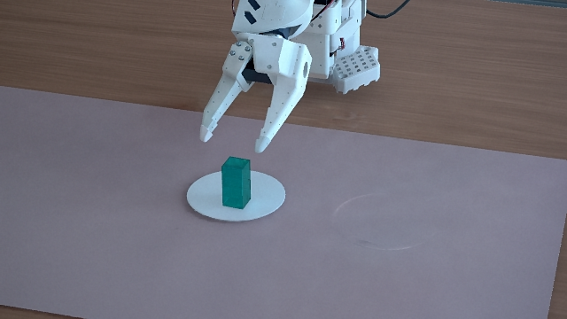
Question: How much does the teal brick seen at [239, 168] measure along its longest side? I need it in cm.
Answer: 4.5 centimeters.

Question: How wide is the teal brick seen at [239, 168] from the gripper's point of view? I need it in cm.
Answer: 2.7 centimeters.

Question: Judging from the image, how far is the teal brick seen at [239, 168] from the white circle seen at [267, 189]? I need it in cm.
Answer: 5.8 centimeters.

